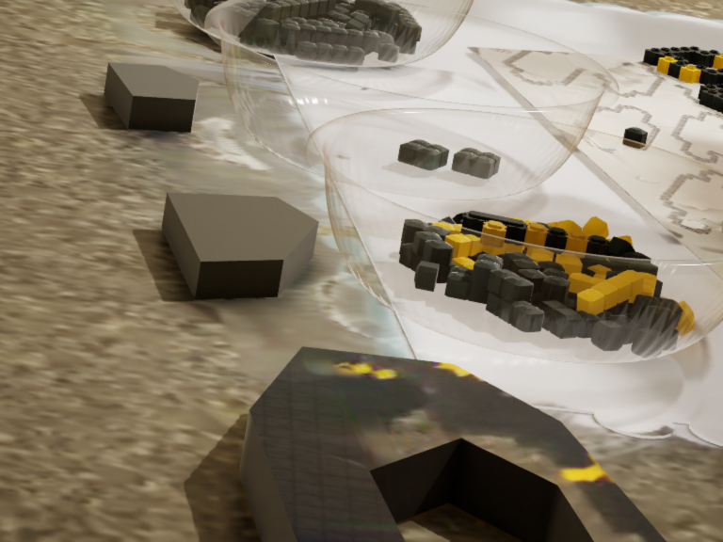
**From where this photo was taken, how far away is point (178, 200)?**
The z-distance from the camera to point (178, 200) is 93.7 centimeters.

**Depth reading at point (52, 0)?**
From the lens, point (52, 0) is about 125.1 centimeters away.

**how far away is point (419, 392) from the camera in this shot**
Seen from the camera, point (419, 392) lies at a depth of 77.5 centimeters.

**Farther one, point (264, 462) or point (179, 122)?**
Comparing point (179, 122) and point (264, 462), the more distant object is point (179, 122).

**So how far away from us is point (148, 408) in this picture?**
From where the picture was taken, point (148, 408) is about 78.4 centimeters away.

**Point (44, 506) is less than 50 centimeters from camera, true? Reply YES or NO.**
NO

